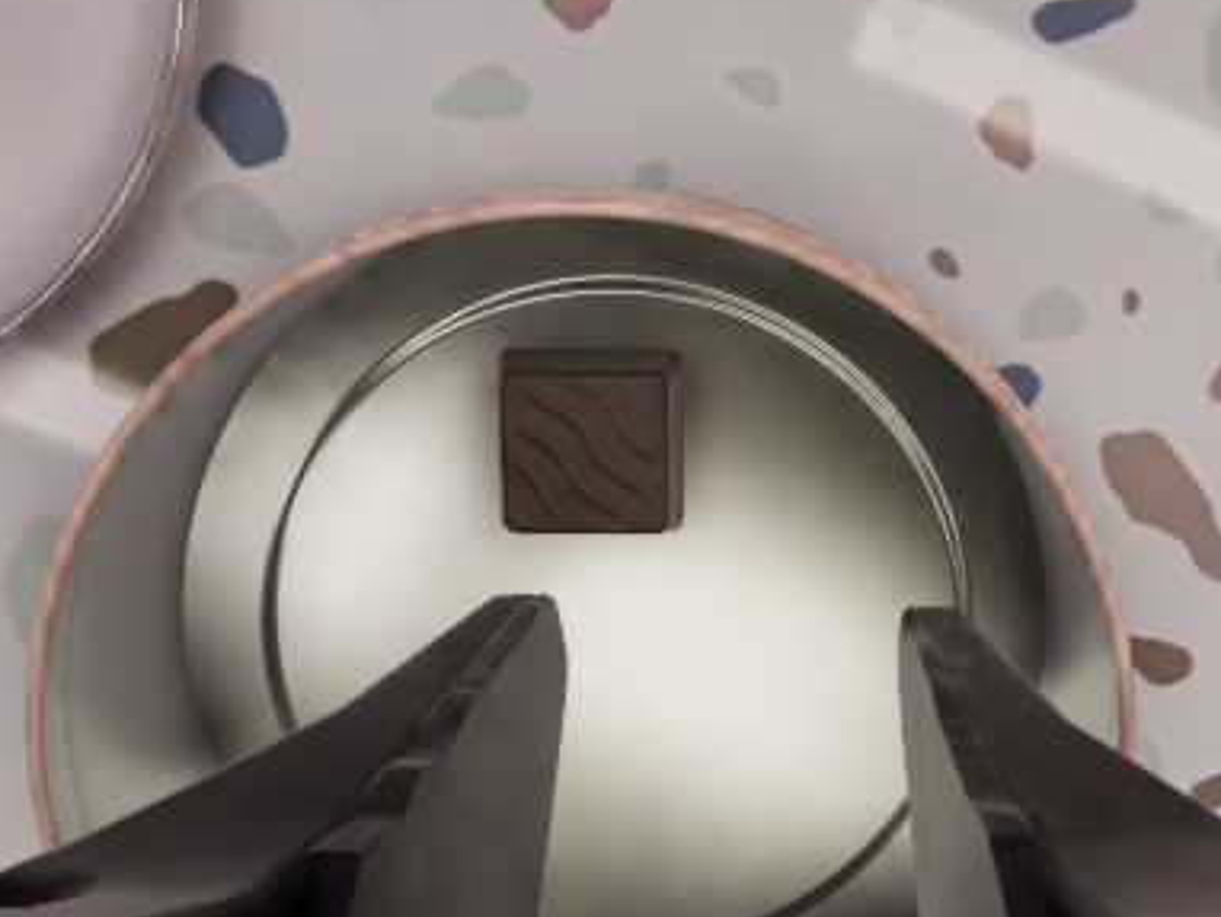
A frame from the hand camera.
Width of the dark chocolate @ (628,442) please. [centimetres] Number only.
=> 2.7
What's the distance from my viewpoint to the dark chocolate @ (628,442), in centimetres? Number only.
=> 23.3
